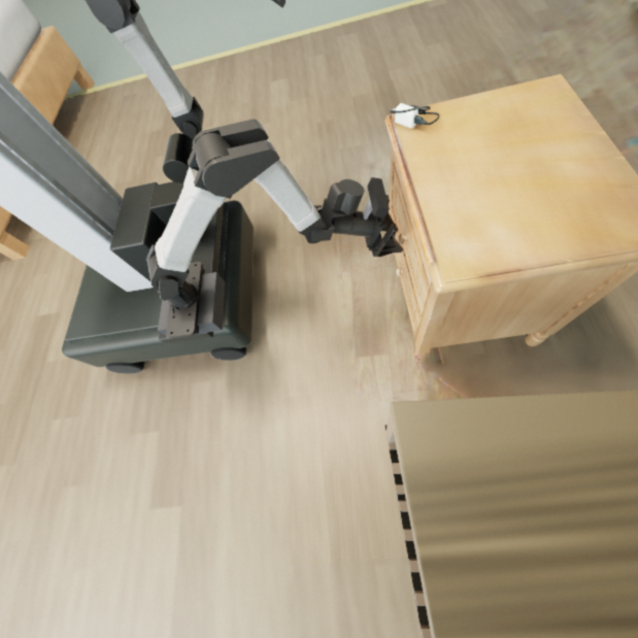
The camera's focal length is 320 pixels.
Query: Range to the light brown wooden furniture located at (411, 258)?
Result: 0.810 m
Query: What's the camera depth reading for pixel (380, 47)?
Result: 1.812 m
Query: Quick one: depth of pixel (431, 423)?
Result: 0.498 m
Query: Less than 1.6 m between the lens and pixel (185, 106)?
Result: yes
Query: Pixel (357, 65) closer than pixel (235, 514)?
Result: no
Query: Camera distance of pixel (510, 349)?
Result: 0.999 m
Query: Tell me the distance between the camera and pixel (289, 73).
Result: 1.868 m
